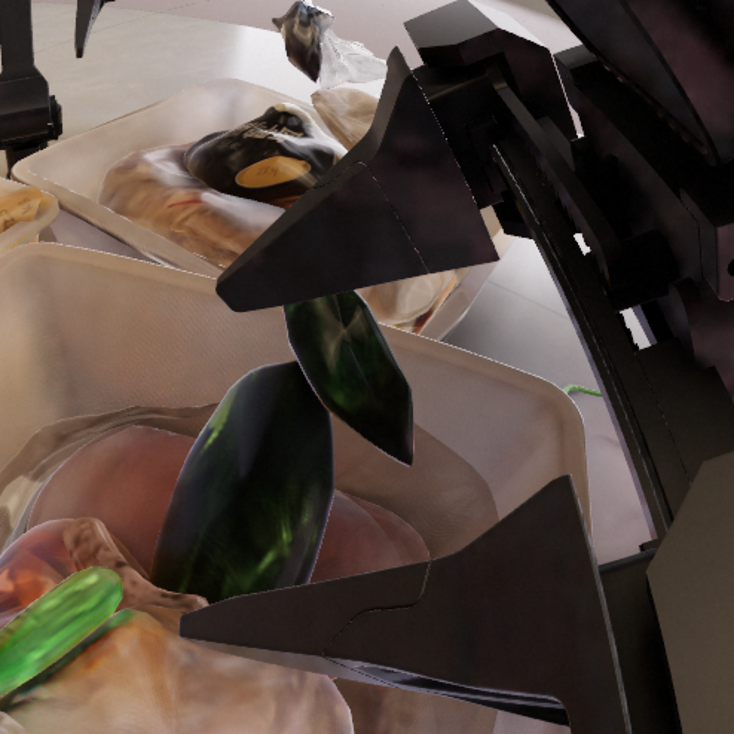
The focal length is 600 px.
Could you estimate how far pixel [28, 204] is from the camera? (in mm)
approximately 410 millimetres
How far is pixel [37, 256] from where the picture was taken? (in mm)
approximately 340 millimetres
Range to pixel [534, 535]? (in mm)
approximately 53 millimetres
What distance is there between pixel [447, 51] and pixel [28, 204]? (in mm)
approximately 408 millimetres
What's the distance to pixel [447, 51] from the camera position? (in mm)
approximately 123 millimetres
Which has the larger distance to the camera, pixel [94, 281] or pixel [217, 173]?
pixel [217, 173]
